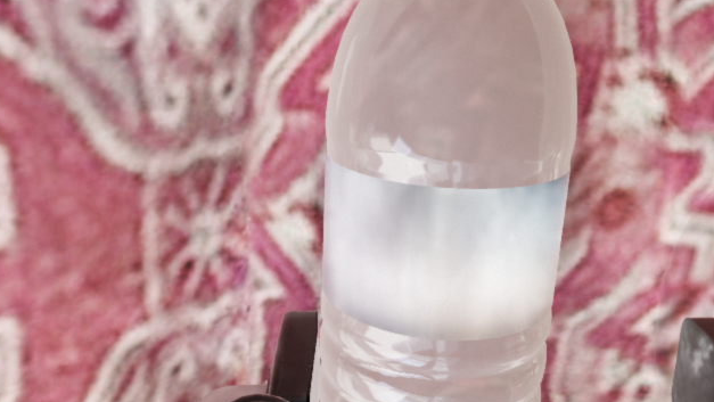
Question: The point at (x=23, y=120) to the point at (x=82, y=355), how far (m)? A rough figure will do.
Answer: 0.06 meters

Question: The point at (x=707, y=377) to the point at (x=42, y=272), how far (m)? A rough figure will do.
Answer: 0.14 meters

Question: The point at (x=275, y=272) to the point at (x=641, y=331), how far (m)? A rough figure will do.
Answer: 0.11 meters

Question: What's the distance to the point at (x=641, y=331) from the camera position (m)? A rough figure will do.
Answer: 0.22 meters

Question: i need the depth for the point at (x=275, y=272)
I need it in m. A rough figure will do.
Answer: 0.21 meters

Question: How far into the scene is the point at (x=82, y=355), counting from the camera (m)? A rough figure will do.
Answer: 0.17 meters

Question: Could you estimate how far the point at (x=707, y=377) is from the camera (m)? A rough figure will do.
Answer: 0.15 meters

